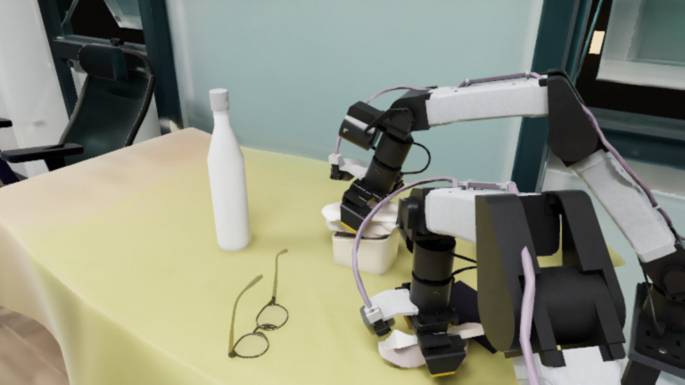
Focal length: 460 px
measured depth of the tall white bottle at 230,211	93.1 cm
the tall white bottle at 230,211 grip opening	6.9 cm
the office chair at 123,110 vs the thin dark framed eyeglasses at 243,349 farther	the office chair
length (the tall white bottle at 230,211)	29.5 cm
